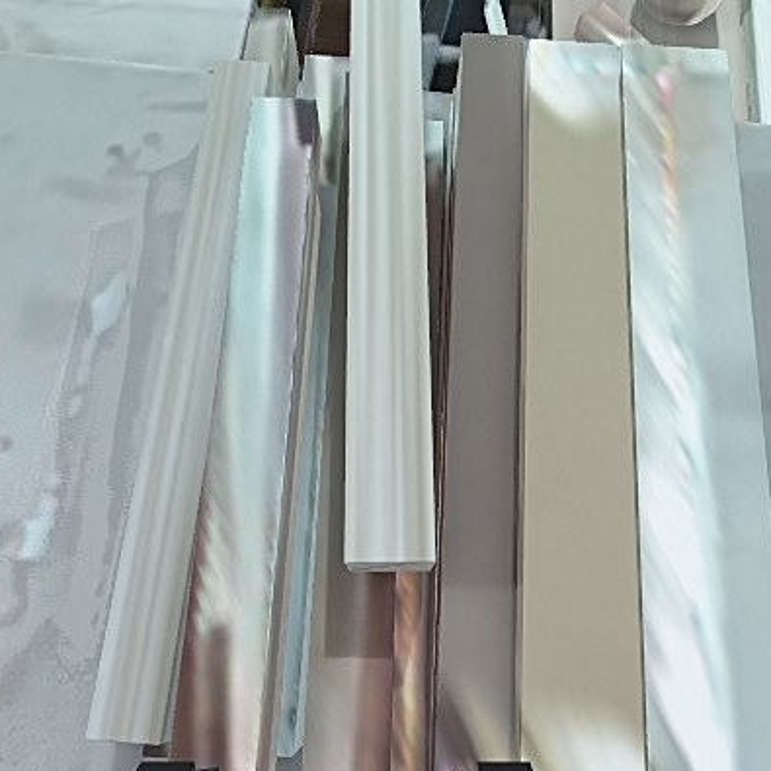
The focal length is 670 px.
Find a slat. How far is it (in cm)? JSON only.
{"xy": [260, 490], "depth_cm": 16.9}
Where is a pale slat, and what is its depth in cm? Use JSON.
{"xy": [391, 364], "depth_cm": 17.5}
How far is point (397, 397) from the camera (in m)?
0.173
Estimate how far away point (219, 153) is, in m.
0.207
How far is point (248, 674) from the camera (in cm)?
15.6
